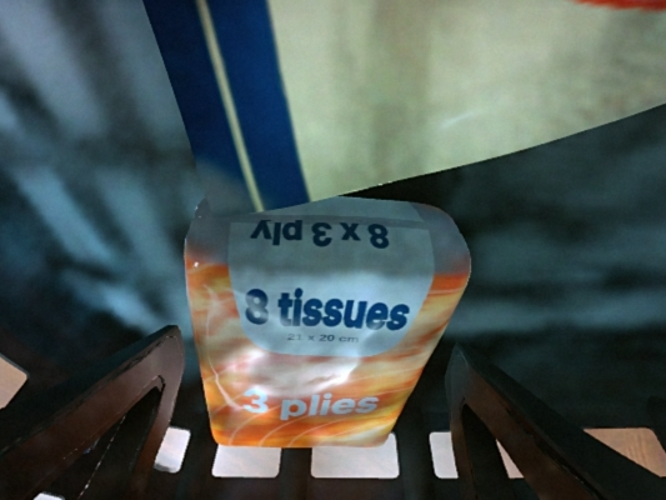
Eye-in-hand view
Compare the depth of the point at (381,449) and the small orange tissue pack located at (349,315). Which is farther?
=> point at (381,449)
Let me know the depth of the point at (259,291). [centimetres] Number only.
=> 6.1
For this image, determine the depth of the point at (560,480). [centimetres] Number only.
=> 5.0
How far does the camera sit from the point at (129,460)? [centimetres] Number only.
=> 7.4
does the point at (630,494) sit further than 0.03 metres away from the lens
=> Yes.
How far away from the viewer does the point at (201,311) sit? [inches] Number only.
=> 2.6
